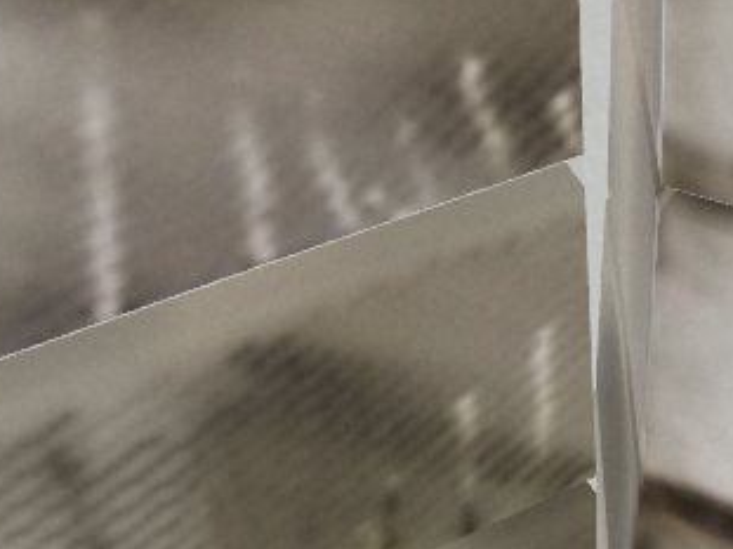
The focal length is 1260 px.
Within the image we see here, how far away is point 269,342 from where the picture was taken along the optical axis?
0.20 m

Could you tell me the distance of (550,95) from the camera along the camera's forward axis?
190 millimetres

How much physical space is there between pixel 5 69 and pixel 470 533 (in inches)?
4.97

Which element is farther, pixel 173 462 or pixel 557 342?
pixel 557 342

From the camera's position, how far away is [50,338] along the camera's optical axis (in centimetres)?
17.5

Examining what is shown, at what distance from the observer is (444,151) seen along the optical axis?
0.614 ft

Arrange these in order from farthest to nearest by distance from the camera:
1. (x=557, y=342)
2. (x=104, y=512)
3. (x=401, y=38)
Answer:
(x=557, y=342) > (x=104, y=512) > (x=401, y=38)

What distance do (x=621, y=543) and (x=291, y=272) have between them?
0.14 metres

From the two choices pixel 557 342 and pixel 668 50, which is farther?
pixel 557 342

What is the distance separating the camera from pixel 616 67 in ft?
0.97

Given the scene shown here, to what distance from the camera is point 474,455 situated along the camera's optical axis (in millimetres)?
227

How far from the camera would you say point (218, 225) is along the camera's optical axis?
0.18 meters

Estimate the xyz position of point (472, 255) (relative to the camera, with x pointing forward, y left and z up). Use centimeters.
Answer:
(20.3, -1.7, 0.3)

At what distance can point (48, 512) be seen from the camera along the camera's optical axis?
7.59 inches

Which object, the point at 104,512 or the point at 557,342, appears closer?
the point at 104,512

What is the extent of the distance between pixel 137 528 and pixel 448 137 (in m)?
0.08

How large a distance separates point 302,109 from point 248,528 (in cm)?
7.6

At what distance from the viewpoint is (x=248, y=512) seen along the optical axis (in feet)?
0.69

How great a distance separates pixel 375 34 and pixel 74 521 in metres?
0.09

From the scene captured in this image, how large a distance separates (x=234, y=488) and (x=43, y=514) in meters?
0.03

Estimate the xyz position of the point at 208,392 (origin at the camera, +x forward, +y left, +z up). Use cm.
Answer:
(19.5, 2.4, -1.8)

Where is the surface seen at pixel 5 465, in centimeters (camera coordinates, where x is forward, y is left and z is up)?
(18.5, 5.1, -2.7)

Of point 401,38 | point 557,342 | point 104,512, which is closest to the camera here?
point 401,38
